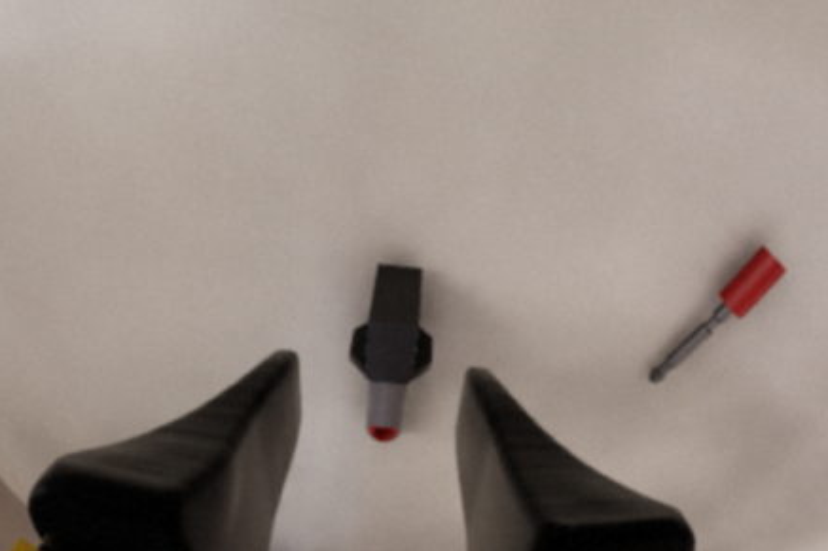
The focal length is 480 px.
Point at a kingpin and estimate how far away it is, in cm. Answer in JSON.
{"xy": [387, 328], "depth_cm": 12.9}
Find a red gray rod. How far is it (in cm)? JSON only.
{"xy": [749, 288], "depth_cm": 13.7}
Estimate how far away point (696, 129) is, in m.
0.13
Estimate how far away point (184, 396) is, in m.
0.19
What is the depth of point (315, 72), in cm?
12.7
